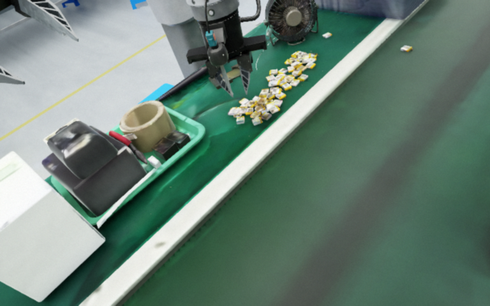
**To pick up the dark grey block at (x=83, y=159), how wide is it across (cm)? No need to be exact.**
7

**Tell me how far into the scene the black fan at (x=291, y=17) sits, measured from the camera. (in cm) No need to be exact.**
78

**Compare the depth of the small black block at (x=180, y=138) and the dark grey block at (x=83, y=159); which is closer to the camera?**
dark grey block

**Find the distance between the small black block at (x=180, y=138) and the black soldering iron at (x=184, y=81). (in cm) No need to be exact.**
22

